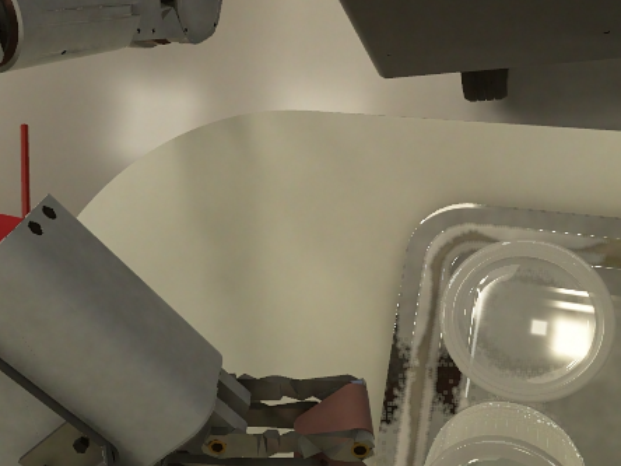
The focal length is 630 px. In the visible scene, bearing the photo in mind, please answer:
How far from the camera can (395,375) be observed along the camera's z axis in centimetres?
36.5

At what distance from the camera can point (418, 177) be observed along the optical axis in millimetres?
394

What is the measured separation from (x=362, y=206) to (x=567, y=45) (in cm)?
26.7

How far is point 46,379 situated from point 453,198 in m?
0.270

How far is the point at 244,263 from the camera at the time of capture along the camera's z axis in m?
0.420

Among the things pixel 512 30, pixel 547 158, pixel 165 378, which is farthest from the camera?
pixel 512 30

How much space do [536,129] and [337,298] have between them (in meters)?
0.153

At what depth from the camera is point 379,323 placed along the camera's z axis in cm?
38.8

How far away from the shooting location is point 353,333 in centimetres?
39.2

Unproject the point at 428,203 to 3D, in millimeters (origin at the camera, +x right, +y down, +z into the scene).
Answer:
(71, -18, 390)

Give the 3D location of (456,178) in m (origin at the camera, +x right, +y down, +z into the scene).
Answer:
(0.087, -0.033, 0.387)

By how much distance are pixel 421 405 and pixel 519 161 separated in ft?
0.498

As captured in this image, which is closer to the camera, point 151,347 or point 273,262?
point 151,347

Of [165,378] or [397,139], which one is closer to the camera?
[165,378]

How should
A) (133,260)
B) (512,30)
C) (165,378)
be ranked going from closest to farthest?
(165,378) < (133,260) < (512,30)

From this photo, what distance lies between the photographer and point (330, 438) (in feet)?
0.652

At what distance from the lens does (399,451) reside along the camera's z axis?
35.9 cm

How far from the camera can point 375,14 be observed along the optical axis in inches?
19.58

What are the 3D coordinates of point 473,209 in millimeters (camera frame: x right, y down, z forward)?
(91, -13, 366)

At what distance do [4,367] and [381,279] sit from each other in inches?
9.99

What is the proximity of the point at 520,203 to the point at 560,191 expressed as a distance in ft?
0.071

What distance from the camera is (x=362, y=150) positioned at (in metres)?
0.407
